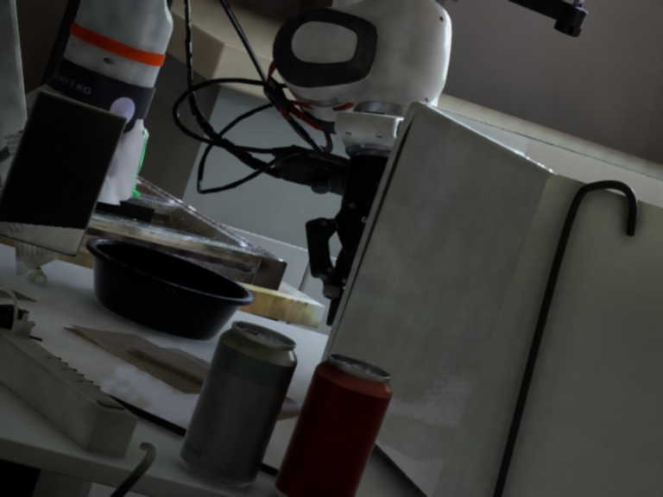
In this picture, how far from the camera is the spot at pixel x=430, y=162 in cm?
234
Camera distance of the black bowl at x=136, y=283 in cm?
251
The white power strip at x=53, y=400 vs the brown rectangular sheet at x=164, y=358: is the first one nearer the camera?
yes
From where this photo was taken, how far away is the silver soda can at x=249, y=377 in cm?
199
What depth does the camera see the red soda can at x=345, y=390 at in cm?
200
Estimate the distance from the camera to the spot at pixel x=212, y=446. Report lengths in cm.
200
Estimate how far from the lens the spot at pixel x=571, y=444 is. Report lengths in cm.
215
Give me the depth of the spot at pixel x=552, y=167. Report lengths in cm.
214
